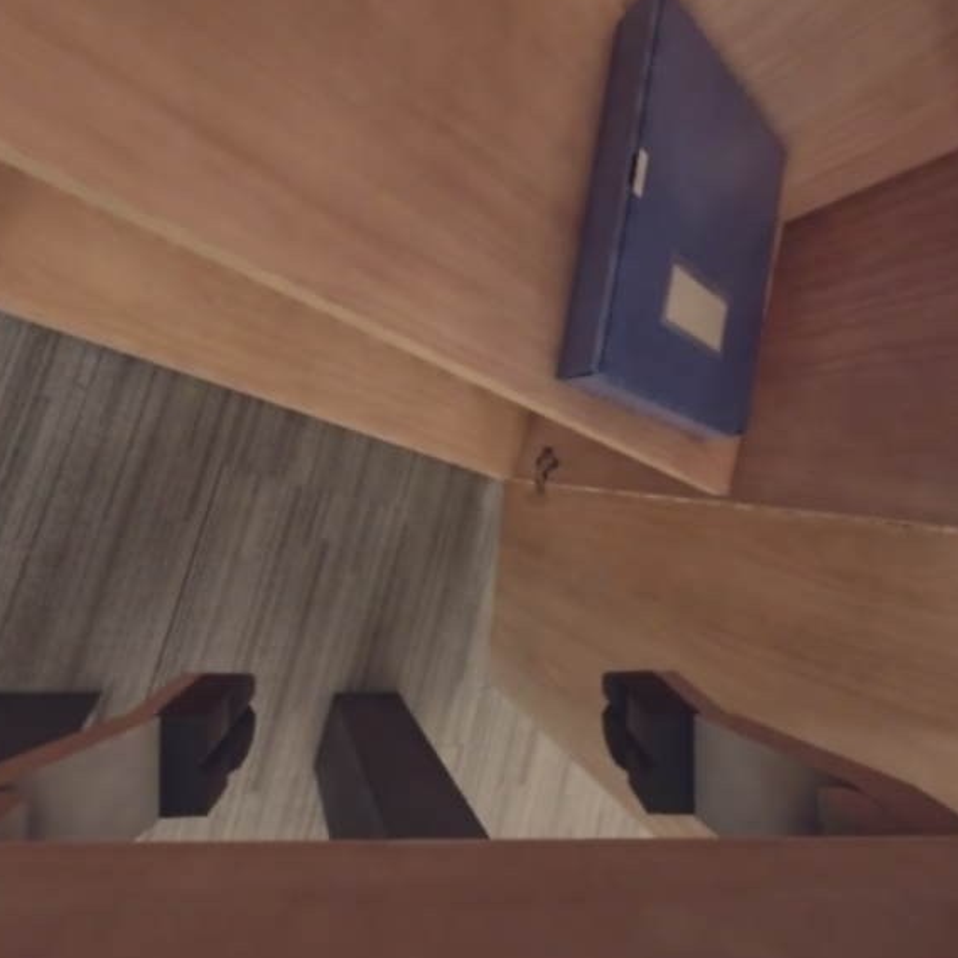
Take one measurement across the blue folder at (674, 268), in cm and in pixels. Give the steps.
True size ~ 32.7 cm
Edge pixels: (649, 416), (712, 45)
Size in the image = sqrt((712 - 649)**2 + (416 - 45)**2) = 376 px
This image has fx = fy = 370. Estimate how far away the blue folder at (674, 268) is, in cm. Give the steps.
Depth = focal length * true size / size in the image = 370 * 32.7 / 376 = 32.2 cm
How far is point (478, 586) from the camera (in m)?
0.87
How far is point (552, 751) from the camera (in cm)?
100.9
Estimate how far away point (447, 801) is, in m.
0.53
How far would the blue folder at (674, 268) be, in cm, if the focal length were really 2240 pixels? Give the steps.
Depth = focal length * true size / size in the image = 2240 * 32.7 / 376 = 194.8 cm
